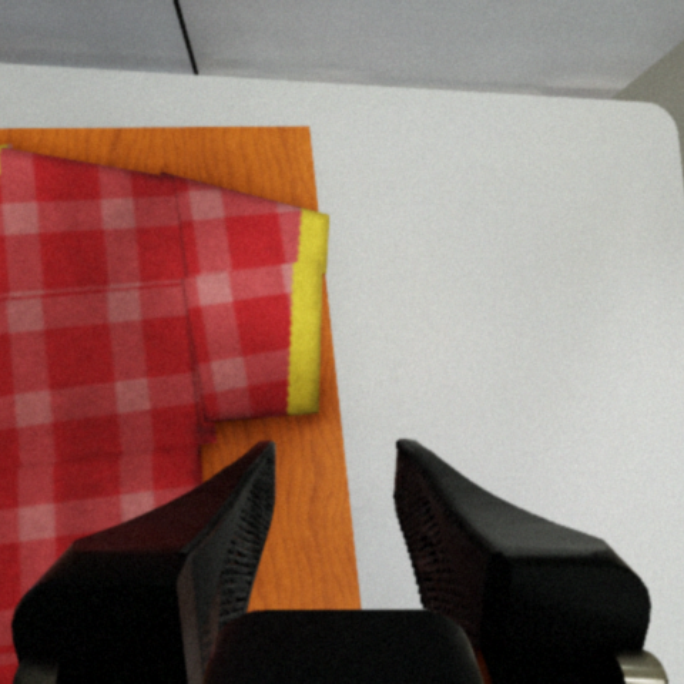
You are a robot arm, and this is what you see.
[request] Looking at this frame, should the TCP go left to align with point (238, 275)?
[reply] Yes.
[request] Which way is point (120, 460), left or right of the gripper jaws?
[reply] left
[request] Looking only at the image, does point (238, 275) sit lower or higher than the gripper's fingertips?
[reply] Higher.
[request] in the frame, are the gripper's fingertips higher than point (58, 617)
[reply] Yes.
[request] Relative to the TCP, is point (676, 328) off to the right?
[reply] Yes.
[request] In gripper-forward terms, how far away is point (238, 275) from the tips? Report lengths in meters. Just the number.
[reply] 0.06
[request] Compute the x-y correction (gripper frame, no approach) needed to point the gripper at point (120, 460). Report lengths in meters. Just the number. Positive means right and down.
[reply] (-0.09, 0.02)
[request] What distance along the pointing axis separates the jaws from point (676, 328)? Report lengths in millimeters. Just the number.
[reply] 202
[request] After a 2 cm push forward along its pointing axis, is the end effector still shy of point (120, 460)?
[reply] Yes.
